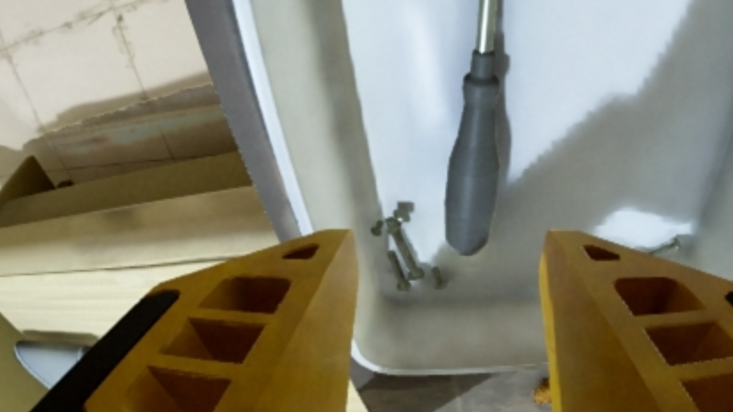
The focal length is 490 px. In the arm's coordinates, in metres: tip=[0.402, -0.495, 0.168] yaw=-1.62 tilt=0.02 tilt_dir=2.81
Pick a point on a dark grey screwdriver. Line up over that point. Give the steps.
Dark grey screwdriver: pixel (481, 169)
Spot straight below the gripper: (445, 54)
Gap right in the image ≈ 0.013 m
Gap up in the image ≈ -0.033 m
Image right, in the arm's axes = (cos(yaw), sin(yaw)) = (cos(-1.62), sin(-1.62)) = (-0.049, -0.999)
Image up, in the arm's axes = (-sin(yaw), cos(yaw)) = (0.999, -0.049)
Move = gap right * image right + gap up * image up = 0.013 * (-0.049, -0.999) + (-0.033) * (0.999, -0.049) = (-0.034, -0.011) m
New position = tip + move = (0.402, -0.495) + (-0.034, -0.011) = (0.368, -0.506) m
Distance to move = sqrt((-0.034)^2 + (-0.011)^2) = 0.036 m
Lined up before the move (within 0.02 m)? 0.036 >= 0.02, so no
